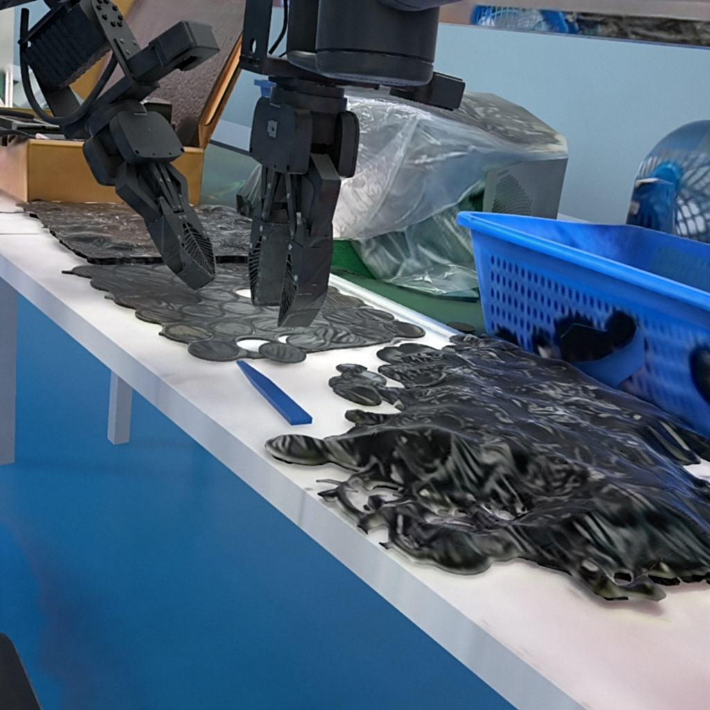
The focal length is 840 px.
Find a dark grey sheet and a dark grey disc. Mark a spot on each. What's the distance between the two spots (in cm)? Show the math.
Dark grey sheet: pixel (163, 306), depth: about 75.6 cm
Dark grey disc: pixel (284, 356), depth: about 67.5 cm
Offset across the image: about 12.4 cm
Depth offset = 75.6 - 67.5 = 8.1 cm
Total distance = sqrt(offset across the image^2 + depth offset^2) = sqrt(12.4^2 + 8.1^2) = 14.8 cm
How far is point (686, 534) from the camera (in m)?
0.464
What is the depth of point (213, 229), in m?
1.045
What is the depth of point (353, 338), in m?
0.746
